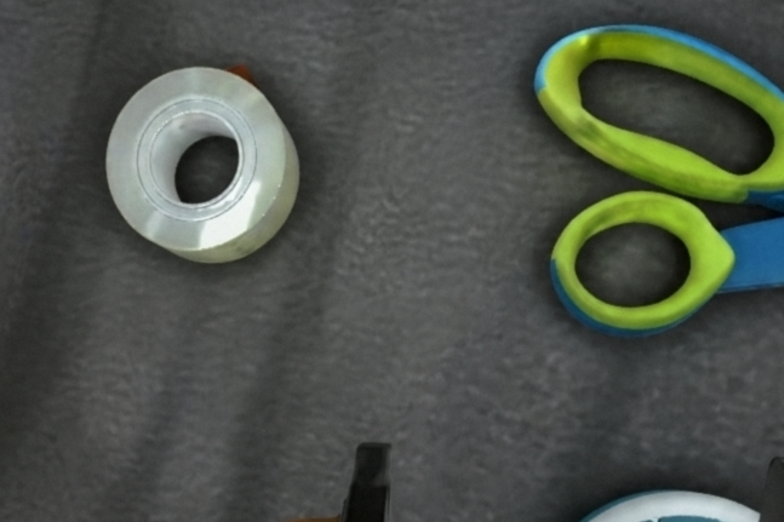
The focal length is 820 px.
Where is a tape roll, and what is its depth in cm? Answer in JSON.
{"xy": [209, 224], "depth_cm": 23.1}
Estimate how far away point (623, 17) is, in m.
0.240
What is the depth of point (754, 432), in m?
0.234
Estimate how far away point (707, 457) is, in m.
0.234
